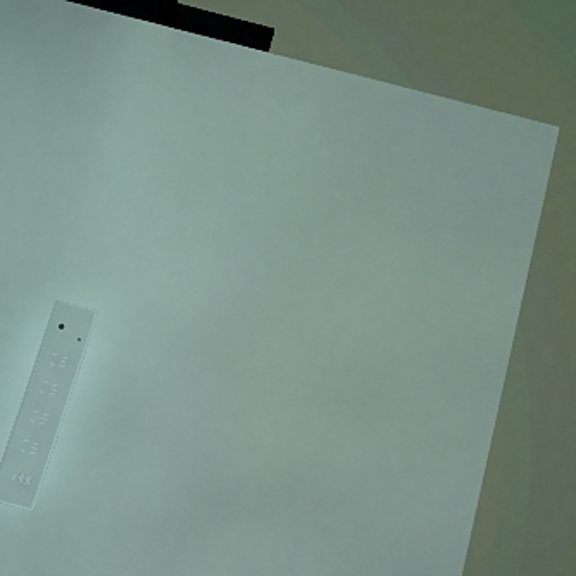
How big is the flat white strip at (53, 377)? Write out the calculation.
Physical span ≈ 29.2 cm
Edge pixels: (10, 507), (77, 305)
Span in pixels = √((77 − 10)² + (507 − 305)²) = 213 px
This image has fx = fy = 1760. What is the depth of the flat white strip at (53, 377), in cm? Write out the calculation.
Distance = focal length × physical span ÷ span in pixels = 1760 × 29.2 ÷ 213 = 241.3 cm
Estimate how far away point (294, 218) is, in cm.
245.4
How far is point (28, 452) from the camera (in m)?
2.311
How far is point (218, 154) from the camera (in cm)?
248.1
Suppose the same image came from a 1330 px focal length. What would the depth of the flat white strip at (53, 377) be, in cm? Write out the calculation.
Distance = focal length × physical span ÷ span in pixels = 1330 × 29.2 ÷ 213 = 182.3 cm
